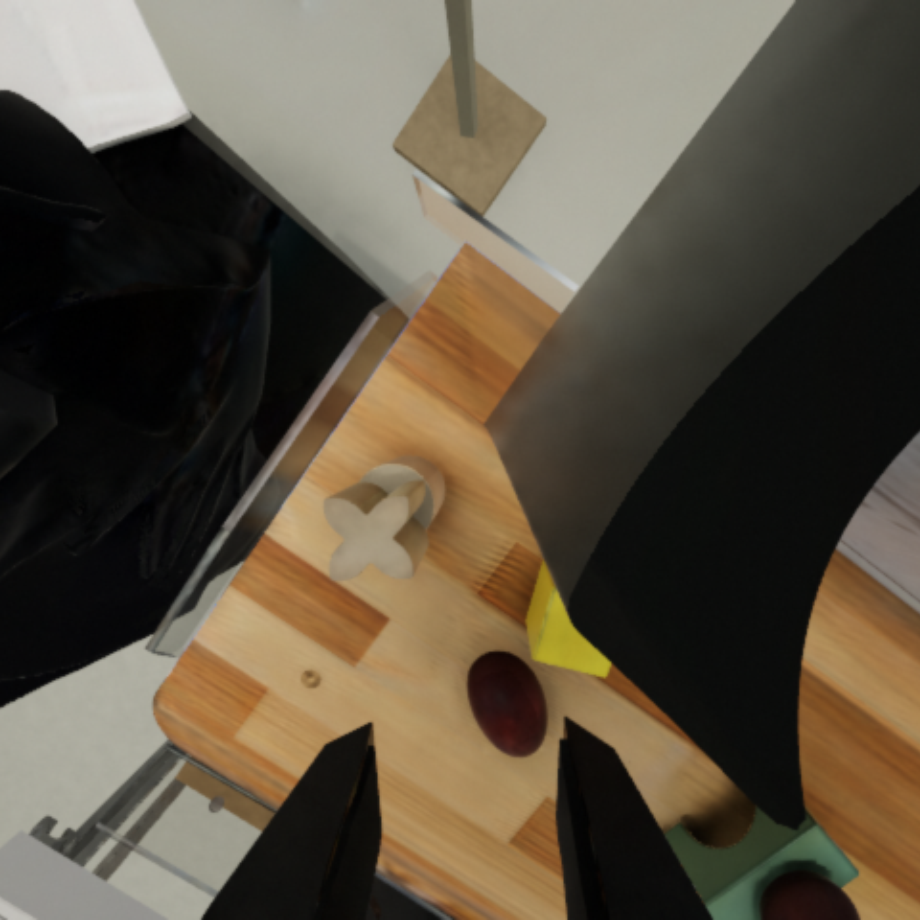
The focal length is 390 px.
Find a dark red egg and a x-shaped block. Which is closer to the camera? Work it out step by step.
Dark red egg: at (512, 683), depth ≈ 16.2 cm
X-shaped block: at (388, 522), depth ≈ 10.9 cm
Depths: 10.9 < 16.2
Closer to the camera: x-shaped block
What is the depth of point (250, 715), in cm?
17.6
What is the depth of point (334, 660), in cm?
17.3
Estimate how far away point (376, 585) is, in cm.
16.9
